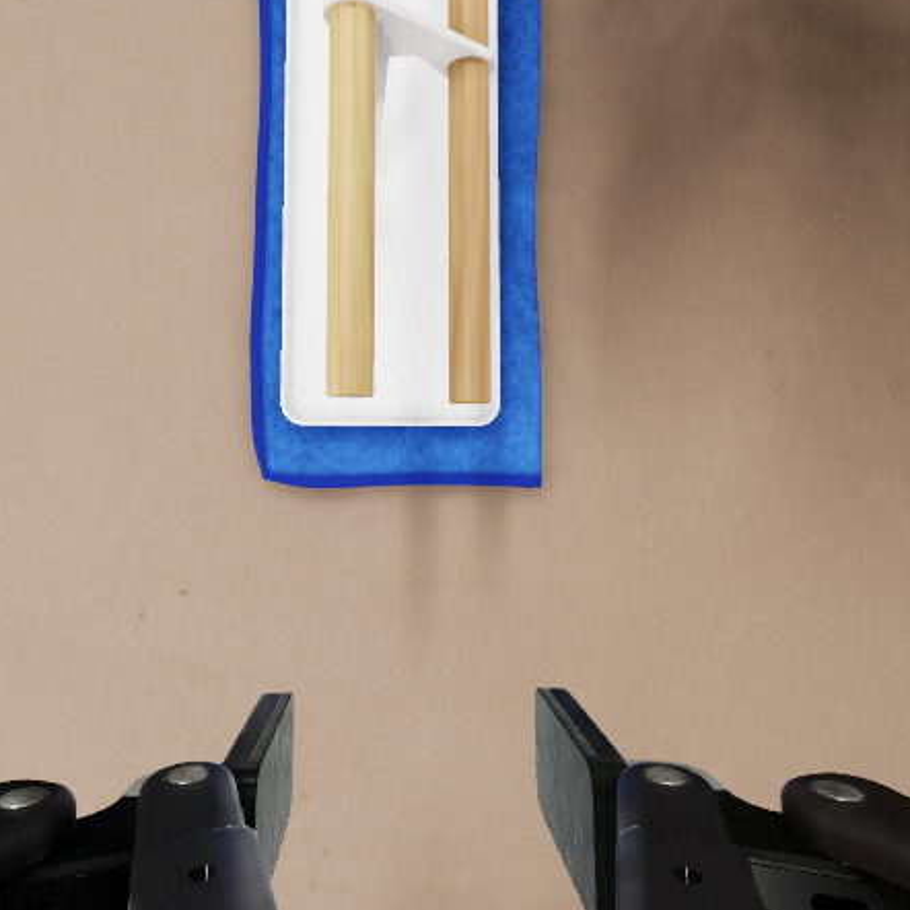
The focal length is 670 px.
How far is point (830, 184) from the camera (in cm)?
35.0
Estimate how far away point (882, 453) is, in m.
0.341
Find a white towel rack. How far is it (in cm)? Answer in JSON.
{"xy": [388, 120], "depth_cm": 33.9}
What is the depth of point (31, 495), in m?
0.334
